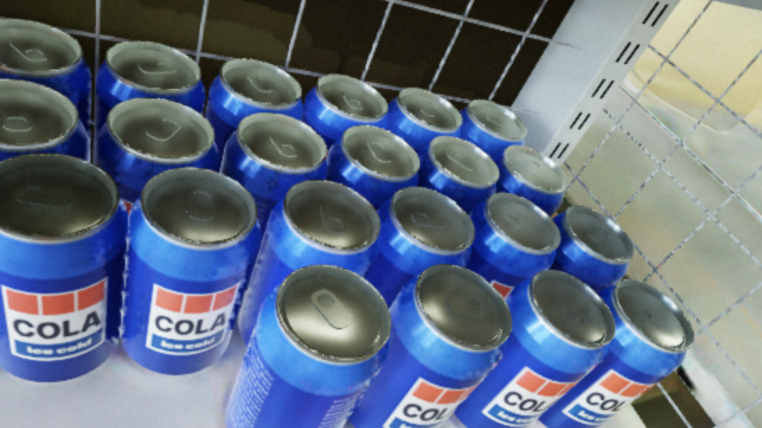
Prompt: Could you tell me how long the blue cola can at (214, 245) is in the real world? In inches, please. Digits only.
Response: 4.6

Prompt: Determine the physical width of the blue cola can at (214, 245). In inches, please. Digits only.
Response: 2.3

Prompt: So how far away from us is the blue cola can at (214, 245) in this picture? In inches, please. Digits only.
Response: 9.7

